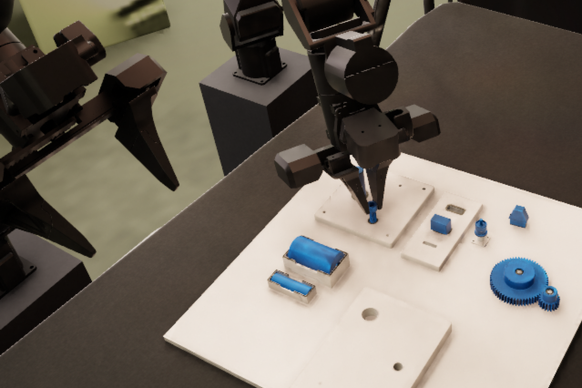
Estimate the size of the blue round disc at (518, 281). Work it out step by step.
Actual size ≈ 6.2 cm
Edge pixels: (490, 281), (548, 281)
Size in the image = 548 - 490 = 58 px
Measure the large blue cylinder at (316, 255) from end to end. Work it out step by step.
Actual size ≈ 5.9 cm
Edge pixels: (290, 245), (337, 264)
Size in the image = √((337 - 290)² + (264 - 245)²) = 51 px
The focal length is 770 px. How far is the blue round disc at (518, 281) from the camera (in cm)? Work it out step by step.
Depth = focal length × actual size / size in the image = 770 × 6.2 / 58 = 82.3 cm
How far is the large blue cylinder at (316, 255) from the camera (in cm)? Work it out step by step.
Depth = focal length × actual size / size in the image = 770 × 5.9 / 51 = 89.1 cm
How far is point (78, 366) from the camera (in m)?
0.831
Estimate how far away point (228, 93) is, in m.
1.198
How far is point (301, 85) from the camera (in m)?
1.217
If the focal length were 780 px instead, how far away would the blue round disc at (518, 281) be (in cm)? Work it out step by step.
Depth = focal length × actual size / size in the image = 780 × 6.2 / 58 = 83.4 cm
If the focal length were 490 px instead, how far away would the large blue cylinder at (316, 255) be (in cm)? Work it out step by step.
Depth = focal length × actual size / size in the image = 490 × 5.9 / 51 = 56.7 cm
